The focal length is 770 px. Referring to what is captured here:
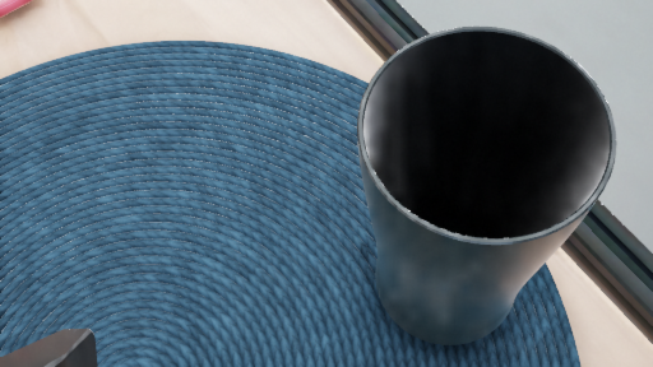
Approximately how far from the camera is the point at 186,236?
0.361 m

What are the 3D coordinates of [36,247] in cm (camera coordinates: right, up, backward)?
(-13.6, -3.0, -36.2)

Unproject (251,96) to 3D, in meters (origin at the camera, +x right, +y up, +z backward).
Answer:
(-0.038, 0.045, -0.397)

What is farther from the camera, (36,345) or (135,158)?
(135,158)

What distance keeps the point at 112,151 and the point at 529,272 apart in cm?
22.2

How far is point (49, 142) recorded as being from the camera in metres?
0.389

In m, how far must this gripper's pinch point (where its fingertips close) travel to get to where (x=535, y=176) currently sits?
0.194

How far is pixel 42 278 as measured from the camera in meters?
0.354

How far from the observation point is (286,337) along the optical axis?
1.106 ft

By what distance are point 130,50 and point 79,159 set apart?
69 millimetres

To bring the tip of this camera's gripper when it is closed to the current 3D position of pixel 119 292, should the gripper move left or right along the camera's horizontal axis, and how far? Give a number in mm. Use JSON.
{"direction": "left", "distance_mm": 101}

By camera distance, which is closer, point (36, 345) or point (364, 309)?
point (36, 345)

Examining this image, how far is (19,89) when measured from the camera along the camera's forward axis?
40.5cm

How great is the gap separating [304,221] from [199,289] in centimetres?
5.8

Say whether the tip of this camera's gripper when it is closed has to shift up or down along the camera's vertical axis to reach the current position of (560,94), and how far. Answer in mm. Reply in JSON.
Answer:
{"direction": "up", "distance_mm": 55}

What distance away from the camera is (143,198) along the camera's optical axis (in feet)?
1.222

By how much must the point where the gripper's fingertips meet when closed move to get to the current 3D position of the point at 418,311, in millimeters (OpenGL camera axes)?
(28, -24, -190)

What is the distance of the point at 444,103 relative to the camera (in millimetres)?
281

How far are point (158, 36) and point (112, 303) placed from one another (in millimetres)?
154

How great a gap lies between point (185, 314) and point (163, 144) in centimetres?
9.0

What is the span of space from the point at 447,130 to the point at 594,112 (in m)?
0.066

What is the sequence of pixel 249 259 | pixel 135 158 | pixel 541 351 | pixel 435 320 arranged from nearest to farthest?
pixel 435 320
pixel 541 351
pixel 249 259
pixel 135 158

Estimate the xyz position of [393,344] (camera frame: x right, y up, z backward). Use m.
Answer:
(0.029, -0.070, -0.334)

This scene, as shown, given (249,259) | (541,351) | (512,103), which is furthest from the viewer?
(249,259)

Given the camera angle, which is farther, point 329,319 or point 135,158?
point 135,158

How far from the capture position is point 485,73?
0.267 m

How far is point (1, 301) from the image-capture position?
350mm
